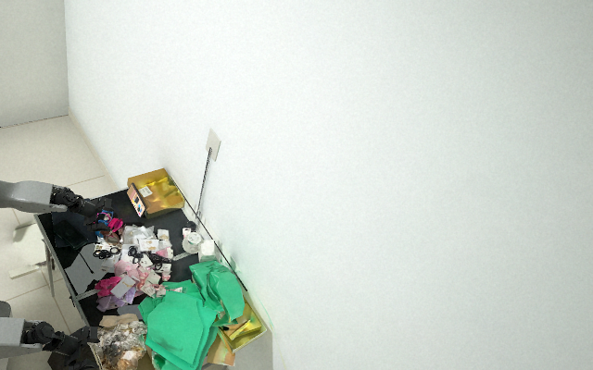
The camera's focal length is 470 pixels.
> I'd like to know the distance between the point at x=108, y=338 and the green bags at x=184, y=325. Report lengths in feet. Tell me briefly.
Roughly 1 foot in a straight line.
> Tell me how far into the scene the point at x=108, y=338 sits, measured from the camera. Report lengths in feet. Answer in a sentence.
It's 6 feet away.
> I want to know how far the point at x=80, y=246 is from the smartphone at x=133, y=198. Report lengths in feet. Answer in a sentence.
The distance is about 1 foot.
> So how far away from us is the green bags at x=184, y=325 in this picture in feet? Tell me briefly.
Looks like 6 feet.
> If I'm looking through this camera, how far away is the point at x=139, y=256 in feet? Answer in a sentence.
The point at x=139, y=256 sits about 7 feet away.
